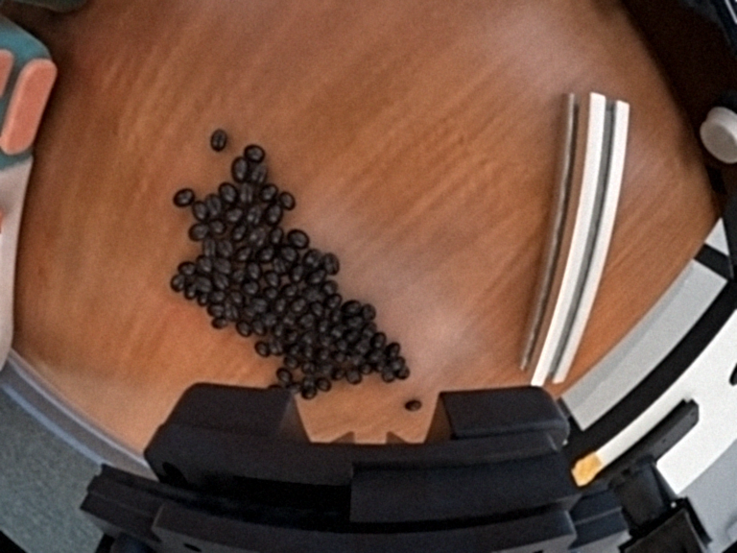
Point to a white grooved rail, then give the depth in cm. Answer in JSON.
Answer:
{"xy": [542, 345], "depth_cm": 13.8}

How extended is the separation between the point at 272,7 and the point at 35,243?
169 millimetres

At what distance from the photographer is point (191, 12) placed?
0.287 ft

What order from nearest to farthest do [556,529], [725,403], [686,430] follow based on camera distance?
1. [556,529]
2. [686,430]
3. [725,403]

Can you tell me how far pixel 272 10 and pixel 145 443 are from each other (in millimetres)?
269

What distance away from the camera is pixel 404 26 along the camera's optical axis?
97mm

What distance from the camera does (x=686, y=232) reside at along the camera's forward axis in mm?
139

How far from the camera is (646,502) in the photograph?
183 millimetres

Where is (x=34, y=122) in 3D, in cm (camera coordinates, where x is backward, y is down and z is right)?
(-8.1, -6.5, -14.1)

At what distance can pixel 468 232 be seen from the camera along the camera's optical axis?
13.4 centimetres

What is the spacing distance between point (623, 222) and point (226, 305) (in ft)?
0.635

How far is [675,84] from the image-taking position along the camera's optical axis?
9.7cm

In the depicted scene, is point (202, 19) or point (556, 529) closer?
point (556, 529)

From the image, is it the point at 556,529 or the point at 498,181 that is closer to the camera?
the point at 556,529

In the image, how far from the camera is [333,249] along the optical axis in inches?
5.25

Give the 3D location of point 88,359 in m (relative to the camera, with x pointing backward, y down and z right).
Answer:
(-0.153, 0.051, -0.172)

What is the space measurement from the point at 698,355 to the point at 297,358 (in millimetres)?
325

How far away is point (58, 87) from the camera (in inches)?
3.52
